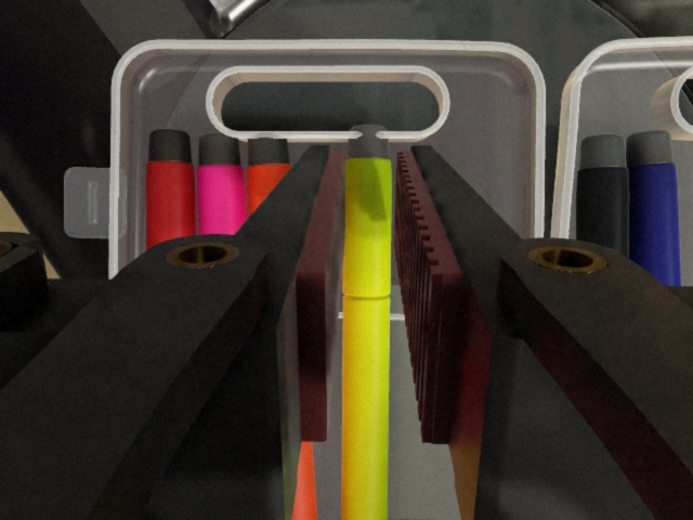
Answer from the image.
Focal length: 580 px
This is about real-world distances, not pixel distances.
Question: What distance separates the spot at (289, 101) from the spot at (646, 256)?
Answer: About 0.095 m.

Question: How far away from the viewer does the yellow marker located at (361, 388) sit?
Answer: About 0.139 m.

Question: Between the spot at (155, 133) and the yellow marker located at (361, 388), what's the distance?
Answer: About 0.078 m.

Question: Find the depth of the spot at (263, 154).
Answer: About 0.137 m.

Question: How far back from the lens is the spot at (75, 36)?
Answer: About 0.163 m.

